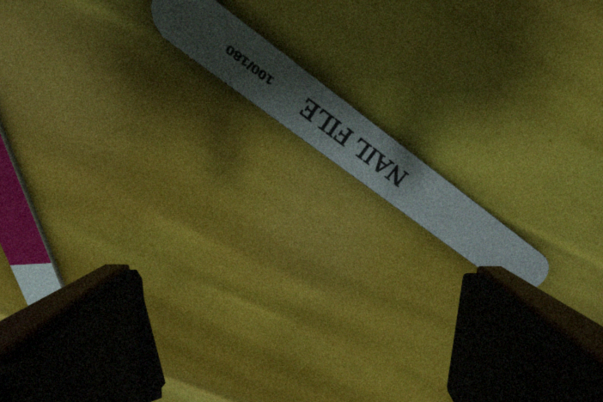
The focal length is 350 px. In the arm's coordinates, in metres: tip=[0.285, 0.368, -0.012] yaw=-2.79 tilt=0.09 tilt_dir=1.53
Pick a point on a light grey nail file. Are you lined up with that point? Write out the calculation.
Light grey nail file: at (384, 157)
Spot straight below the gripper: (314, 210)
Offset right in the image ~ 0.026 m
Offset up in the image ~ 0.021 m
Image right, in the arm's axes = (cos(yaw), sin(yaw)) = (cos(-2.79), sin(-2.79)) = (-0.939, -0.344)
Image up, in the arm's axes = (-sin(yaw), cos(yaw)) = (0.344, -0.939)
Move = offset right * image right + offset up * image up = 0.026 * (-0.939, -0.344) + 0.021 * (0.344, -0.939) = (-0.017, -0.029) m
Target = tip + move = (0.285, 0.368) + (-0.017, -0.029) = (0.268, 0.339) m
Length of the move = sqrt((-0.017)**2 + (-0.029)**2) = 0.034 m
Lined up (within 0.02 m)? 0.034 >= 0.02, so no
